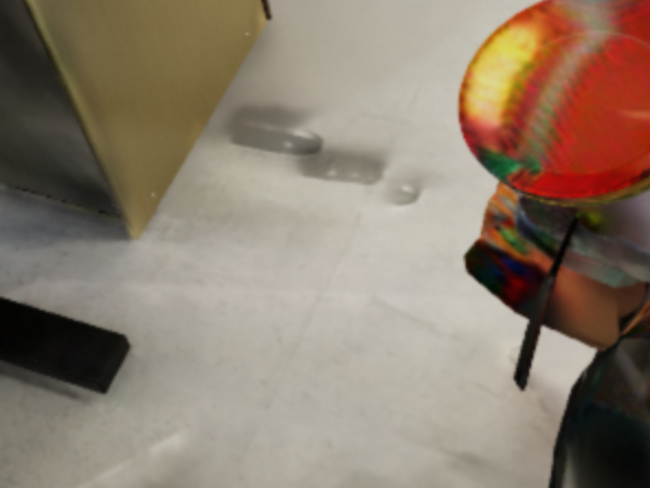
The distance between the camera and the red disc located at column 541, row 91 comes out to seventy-six centimetres.
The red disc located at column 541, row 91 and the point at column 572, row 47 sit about three centimetres from each other.
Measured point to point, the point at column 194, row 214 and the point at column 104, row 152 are eighteen centimetres apart.
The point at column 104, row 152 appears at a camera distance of one hundred forty-six centimetres.
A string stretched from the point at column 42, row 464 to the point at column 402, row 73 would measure sixty-eight centimetres.
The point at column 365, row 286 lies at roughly one hundred fifty-one centimetres from the camera.
